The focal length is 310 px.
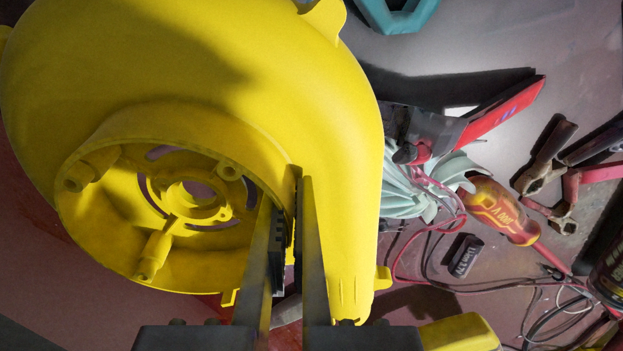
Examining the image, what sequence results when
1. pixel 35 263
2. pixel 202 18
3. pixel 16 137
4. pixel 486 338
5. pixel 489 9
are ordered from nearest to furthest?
1. pixel 202 18
2. pixel 16 137
3. pixel 489 9
4. pixel 35 263
5. pixel 486 338

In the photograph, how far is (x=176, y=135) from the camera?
9.1 cm

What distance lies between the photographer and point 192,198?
5.51 inches

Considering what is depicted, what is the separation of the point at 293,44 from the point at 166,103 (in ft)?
0.154

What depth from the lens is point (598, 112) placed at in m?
0.264

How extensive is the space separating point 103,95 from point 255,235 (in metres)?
0.071

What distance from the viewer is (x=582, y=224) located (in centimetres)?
33.2

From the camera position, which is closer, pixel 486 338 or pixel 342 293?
pixel 342 293

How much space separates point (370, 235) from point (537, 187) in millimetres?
212

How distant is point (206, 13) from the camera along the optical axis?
91 mm

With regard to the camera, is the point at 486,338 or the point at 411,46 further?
the point at 486,338

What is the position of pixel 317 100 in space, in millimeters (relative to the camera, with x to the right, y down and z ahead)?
(2, -25, 107)

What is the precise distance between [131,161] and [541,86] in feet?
0.884

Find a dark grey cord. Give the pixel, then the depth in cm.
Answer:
(593, 331), 43.8 cm

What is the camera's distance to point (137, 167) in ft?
0.396

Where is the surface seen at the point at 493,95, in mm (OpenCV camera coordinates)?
(141, -62, 245)

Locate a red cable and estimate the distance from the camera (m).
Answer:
[452,230], 0.269 m

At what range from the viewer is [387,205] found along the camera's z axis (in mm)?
254

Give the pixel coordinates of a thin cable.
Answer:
(485, 291)

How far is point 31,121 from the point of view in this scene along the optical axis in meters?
0.111
